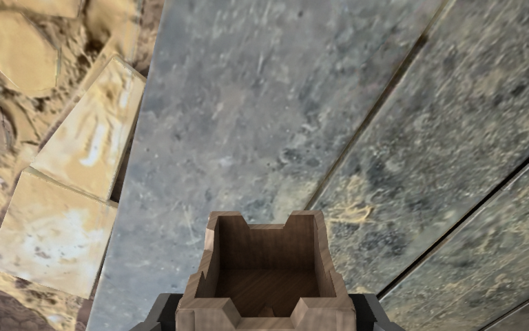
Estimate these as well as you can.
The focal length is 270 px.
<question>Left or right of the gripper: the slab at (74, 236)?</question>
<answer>Left</answer>
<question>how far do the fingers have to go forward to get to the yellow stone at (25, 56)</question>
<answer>Around 24 centimeters</answer>
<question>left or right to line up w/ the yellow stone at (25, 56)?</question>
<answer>Left</answer>
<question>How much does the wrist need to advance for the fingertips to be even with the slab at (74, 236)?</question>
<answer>Around 28 centimeters</answer>
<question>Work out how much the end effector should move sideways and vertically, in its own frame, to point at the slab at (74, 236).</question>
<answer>30 centimeters left, then 12 centimeters down</answer>
